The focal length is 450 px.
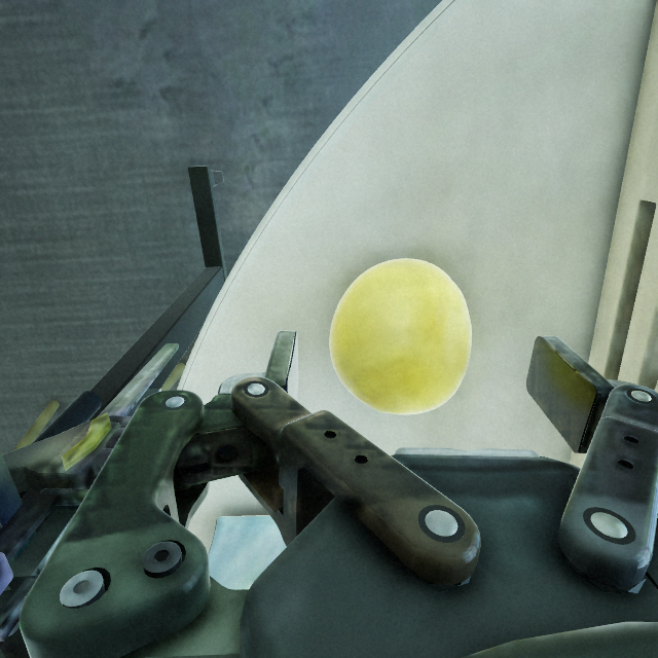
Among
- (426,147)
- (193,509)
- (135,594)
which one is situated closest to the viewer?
(135,594)

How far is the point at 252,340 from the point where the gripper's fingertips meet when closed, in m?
0.07

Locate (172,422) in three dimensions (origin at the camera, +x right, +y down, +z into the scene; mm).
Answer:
(-34, 20, 97)

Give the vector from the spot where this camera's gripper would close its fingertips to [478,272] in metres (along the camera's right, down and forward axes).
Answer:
(0.034, -0.031, 0.024)

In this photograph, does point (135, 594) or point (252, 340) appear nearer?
point (135, 594)

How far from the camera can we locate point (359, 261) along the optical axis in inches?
7.45

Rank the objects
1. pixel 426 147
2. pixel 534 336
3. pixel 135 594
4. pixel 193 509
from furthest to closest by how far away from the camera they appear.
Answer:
pixel 534 336 → pixel 426 147 → pixel 193 509 → pixel 135 594

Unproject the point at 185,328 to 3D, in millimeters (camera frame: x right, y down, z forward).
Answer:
(-275, -1, 859)

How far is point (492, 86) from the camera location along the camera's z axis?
0.533 feet

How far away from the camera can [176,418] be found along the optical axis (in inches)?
3.89

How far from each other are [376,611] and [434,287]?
0.10 metres

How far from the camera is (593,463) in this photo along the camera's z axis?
0.08 m

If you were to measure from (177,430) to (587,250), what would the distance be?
177 mm

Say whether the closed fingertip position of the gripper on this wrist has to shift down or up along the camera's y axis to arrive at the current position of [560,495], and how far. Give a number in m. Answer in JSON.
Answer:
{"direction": "down", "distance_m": 0.024}

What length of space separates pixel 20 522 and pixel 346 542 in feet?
0.98

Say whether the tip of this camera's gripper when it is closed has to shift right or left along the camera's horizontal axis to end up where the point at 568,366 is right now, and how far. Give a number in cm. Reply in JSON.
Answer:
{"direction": "right", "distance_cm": 4.1}

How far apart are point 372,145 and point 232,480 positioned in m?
0.18

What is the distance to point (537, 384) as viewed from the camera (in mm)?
152

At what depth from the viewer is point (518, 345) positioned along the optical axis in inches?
8.09

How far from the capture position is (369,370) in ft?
0.51

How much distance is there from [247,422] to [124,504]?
3.3 centimetres

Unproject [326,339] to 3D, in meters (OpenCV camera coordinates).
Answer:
(-0.001, 0.005, 0.204)

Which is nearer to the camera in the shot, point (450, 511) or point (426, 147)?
point (450, 511)

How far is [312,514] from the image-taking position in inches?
3.80

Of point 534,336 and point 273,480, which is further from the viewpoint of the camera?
point 534,336

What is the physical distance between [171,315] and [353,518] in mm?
829

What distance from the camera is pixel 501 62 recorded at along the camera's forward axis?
0.523 ft
